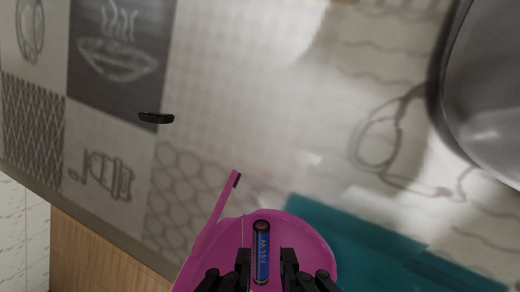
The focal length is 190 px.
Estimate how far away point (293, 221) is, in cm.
13.2
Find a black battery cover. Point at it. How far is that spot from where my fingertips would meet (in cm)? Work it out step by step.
Where the fingertips would meet: at (265, 257), depth ≈ 12.7 cm
Black battery cover: at (166, 119), depth ≈ 15.3 cm
Forward = object depth − fingertip depth = 15.3 − 12.7 = 2.6 cm
Right of the fingertips ≈ -8.1 cm
Down from the fingertips ≈ -9.5 cm
Straight-line distance = √(forward² + right² + down²) = √(2.6² + (-8.1)² + (-9.5)²) = 12.8 cm
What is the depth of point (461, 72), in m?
0.088
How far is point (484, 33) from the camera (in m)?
0.079
